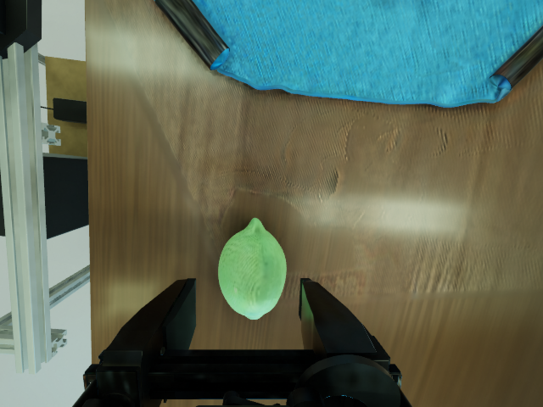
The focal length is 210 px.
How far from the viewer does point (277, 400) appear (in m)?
0.183

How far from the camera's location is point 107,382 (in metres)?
0.056

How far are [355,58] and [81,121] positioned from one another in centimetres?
76.2

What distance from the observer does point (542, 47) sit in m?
0.149

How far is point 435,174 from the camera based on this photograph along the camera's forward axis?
166mm

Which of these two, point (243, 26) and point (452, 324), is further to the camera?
point (452, 324)

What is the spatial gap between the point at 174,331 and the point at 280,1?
0.188 meters

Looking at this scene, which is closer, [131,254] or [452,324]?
[131,254]

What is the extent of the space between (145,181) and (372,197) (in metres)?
0.165

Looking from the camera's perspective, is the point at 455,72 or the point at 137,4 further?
the point at 455,72

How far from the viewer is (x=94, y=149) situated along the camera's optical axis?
5.30 inches

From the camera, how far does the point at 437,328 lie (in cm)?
18.8

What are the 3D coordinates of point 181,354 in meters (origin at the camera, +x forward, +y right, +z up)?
(0.070, -0.032, -0.052)

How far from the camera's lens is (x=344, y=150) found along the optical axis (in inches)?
6.11

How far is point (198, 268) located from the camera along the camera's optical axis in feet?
0.514

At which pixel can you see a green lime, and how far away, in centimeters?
[245,281], 11.7 centimeters

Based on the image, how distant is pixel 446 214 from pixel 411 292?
0.219 ft

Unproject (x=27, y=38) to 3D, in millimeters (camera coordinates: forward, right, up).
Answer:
(159, -206, 138)
